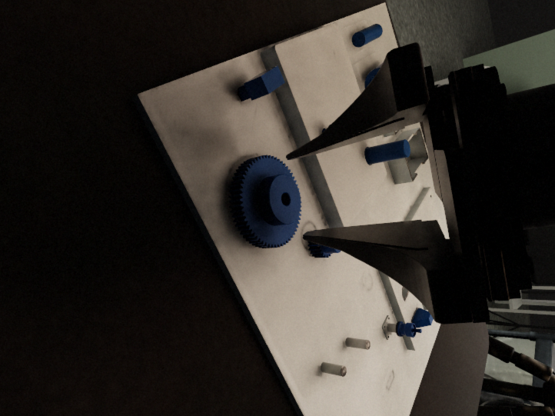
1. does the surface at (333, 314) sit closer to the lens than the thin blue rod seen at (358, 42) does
yep
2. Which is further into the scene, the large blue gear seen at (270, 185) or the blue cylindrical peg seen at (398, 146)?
the blue cylindrical peg
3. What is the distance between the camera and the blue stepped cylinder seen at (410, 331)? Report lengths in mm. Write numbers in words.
three hundred sixty-eight millimetres
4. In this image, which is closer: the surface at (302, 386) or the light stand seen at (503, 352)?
the surface at (302, 386)
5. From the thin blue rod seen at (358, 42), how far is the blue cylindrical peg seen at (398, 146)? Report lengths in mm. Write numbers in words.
one hundred twenty-five millimetres
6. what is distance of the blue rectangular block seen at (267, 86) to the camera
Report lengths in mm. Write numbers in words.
two hundred forty-six millimetres
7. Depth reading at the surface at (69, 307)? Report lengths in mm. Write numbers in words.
one hundred seventy-four millimetres
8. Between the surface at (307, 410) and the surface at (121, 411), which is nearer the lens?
the surface at (121, 411)
